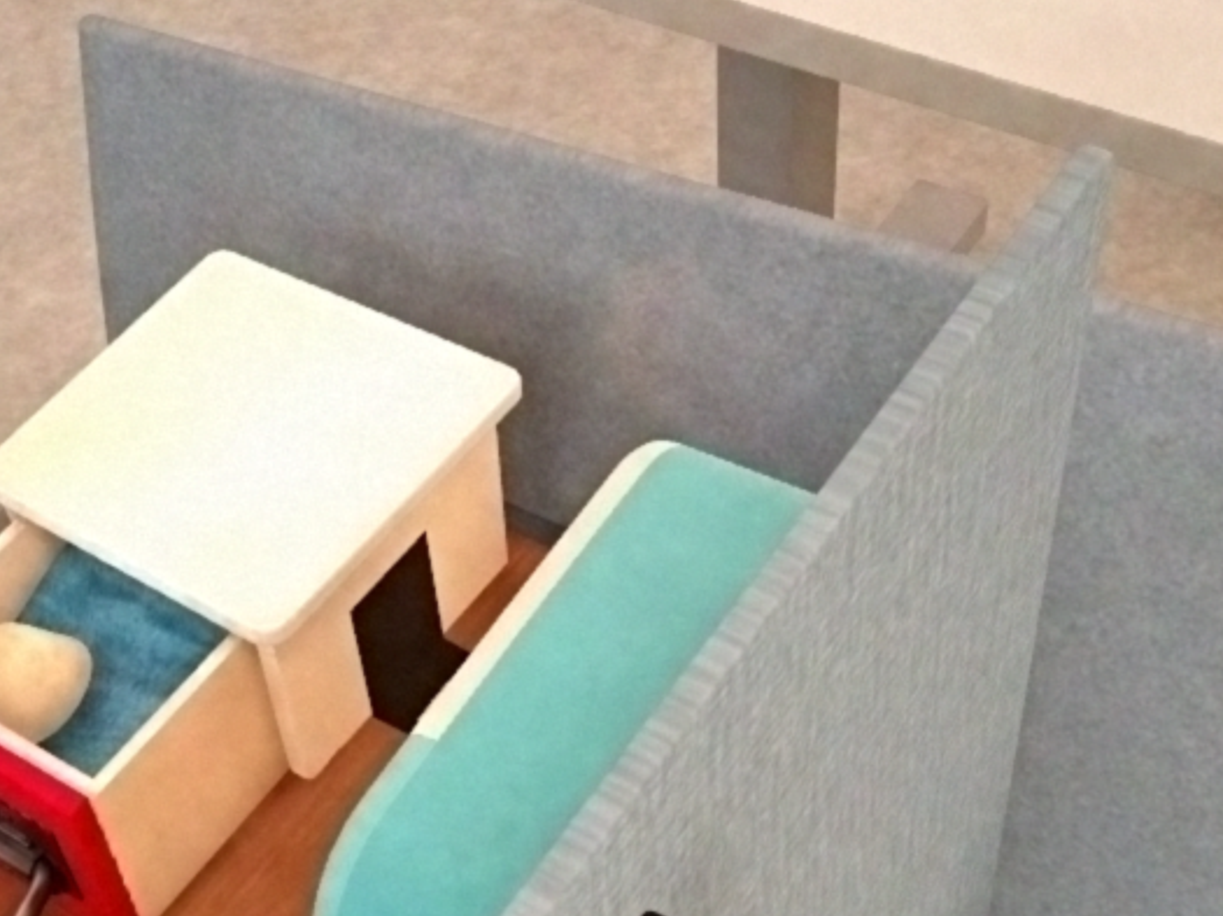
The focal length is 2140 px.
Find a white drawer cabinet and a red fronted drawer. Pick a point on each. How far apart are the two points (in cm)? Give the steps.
White drawer cabinet: pixel (385, 453), depth ≈ 77.3 cm
Red fronted drawer: pixel (87, 847), depth ≈ 72.2 cm
Gap in the image plane ≈ 17.0 cm
Depth gap = 77.3 - 72.2 = 5.1 cm
Distance = √(gap in the image plane² + depth gap²) = √(17.0² + 5.1²) = 17.7 cm
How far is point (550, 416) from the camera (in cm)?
87.0
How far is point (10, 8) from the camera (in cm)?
233.2
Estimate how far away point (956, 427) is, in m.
0.537
